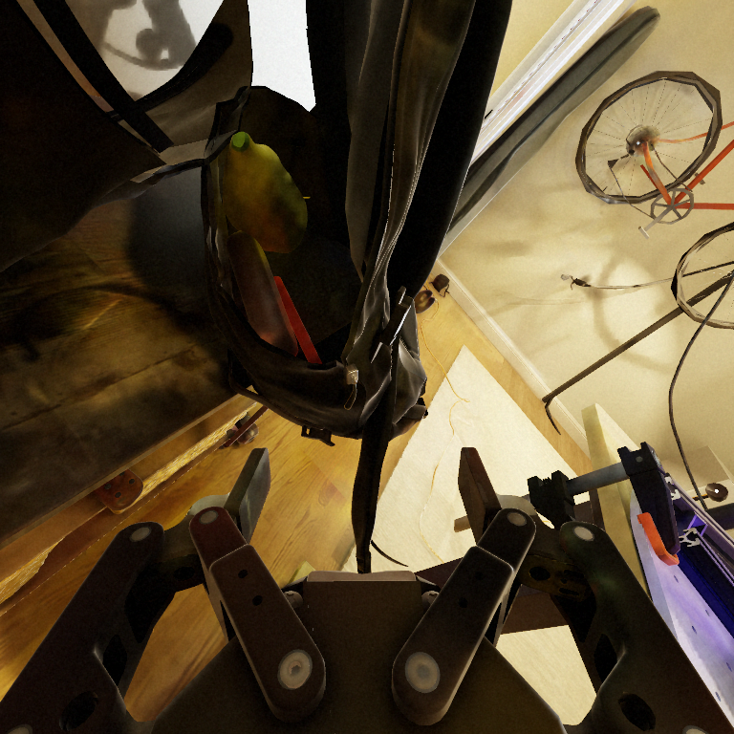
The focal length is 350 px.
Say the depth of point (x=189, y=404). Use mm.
260 mm.

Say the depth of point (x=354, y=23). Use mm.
291 mm.

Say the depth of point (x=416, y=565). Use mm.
1282 mm.

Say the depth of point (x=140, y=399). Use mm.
240 mm.

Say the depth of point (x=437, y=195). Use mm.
226 mm.

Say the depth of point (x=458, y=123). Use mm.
192 mm.

